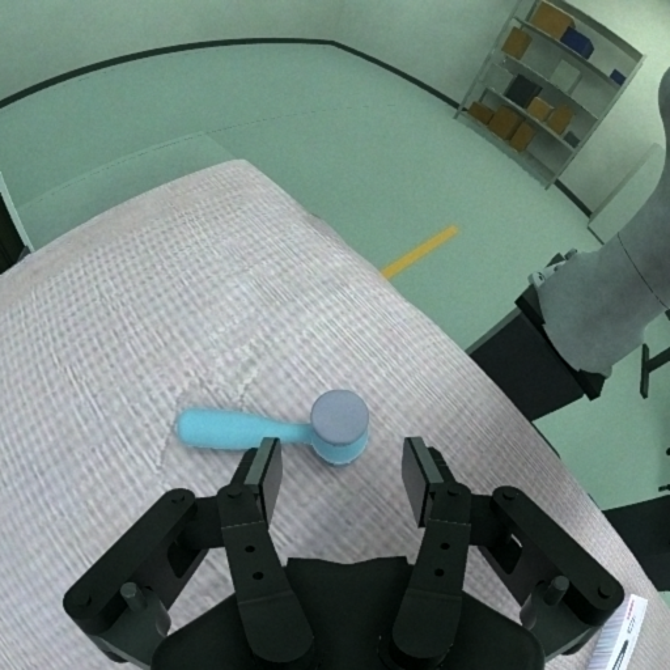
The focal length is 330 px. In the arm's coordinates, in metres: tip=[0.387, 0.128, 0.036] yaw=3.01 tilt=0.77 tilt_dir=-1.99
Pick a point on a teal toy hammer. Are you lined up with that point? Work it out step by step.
Teal toy hammer: at (329, 427)
Where the gripper would land if it went straight down: (304, 478)
Offset right in the image ~ -0.001 m
Offset up in the image ~ 0.020 m
Image right, in the arm's axes = (cos(yaw), sin(yaw)) = (cos(3.01), sin(3.01)) = (-0.991, 0.131)
Image up, in the arm's axes = (-sin(yaw), cos(yaw)) = (-0.131, -0.991)
Move = offset right * image right + offset up * image up = -0.001 * (-0.991, 0.131) + 0.020 * (-0.131, -0.991) = (-0.002, -0.020) m
Goal = tip + move = (0.387, 0.128) + (-0.002, -0.020) = (0.385, 0.108) m
Length of the move = sqrt((-0.002)**2 + (-0.020)**2) = 0.02010 m
Lined up (within 0.02 m)? 0.02010 >= 0.02, so no
